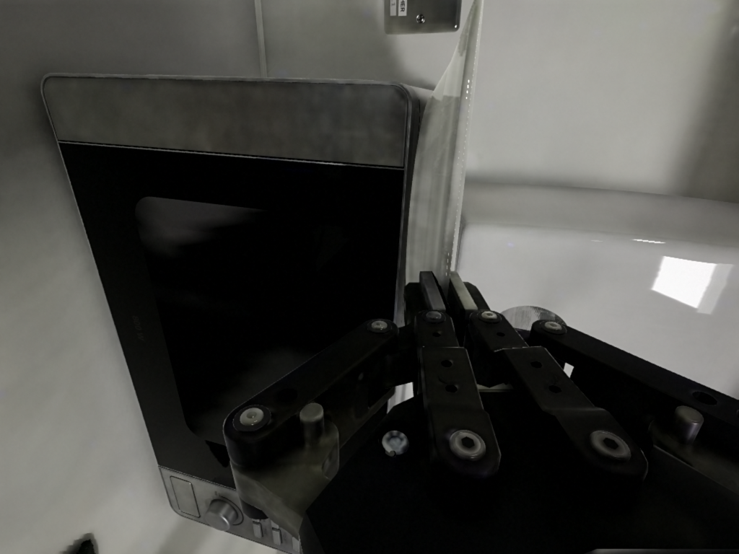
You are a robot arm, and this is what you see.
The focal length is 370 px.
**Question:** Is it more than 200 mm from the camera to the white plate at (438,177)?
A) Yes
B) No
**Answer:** B

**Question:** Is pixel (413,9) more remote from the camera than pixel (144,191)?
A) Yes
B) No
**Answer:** A

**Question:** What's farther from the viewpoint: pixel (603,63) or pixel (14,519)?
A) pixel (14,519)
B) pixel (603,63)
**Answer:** B

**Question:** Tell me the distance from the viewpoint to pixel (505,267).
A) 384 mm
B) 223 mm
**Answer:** A

